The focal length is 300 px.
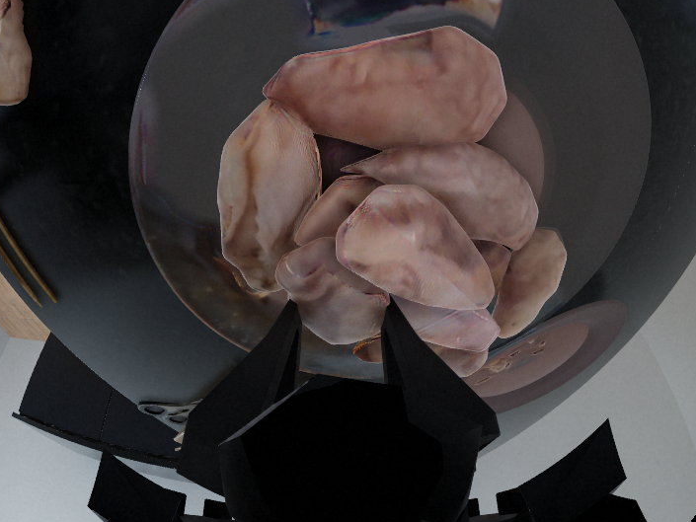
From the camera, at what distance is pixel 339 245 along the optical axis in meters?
0.088

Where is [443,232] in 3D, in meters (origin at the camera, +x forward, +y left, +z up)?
(0.100, -0.033, 0.010)

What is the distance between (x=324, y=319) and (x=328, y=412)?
0.345 feet

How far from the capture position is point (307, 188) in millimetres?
101

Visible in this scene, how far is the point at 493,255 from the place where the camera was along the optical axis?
0.137m

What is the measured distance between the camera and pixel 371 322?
0.414 feet

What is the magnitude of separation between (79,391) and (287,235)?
1649 mm

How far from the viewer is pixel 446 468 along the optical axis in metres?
0.013

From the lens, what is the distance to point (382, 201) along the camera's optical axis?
8.9cm

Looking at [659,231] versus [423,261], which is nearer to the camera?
[423,261]

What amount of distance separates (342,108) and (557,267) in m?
0.132

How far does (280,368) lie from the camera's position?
0.093 meters

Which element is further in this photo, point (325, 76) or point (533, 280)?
point (533, 280)

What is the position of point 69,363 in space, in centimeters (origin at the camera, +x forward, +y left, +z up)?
(105.6, 146.2, -55.4)

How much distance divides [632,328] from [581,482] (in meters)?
0.513

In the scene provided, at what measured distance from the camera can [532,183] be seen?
12.3 centimetres

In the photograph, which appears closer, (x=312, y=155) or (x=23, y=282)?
(x=312, y=155)
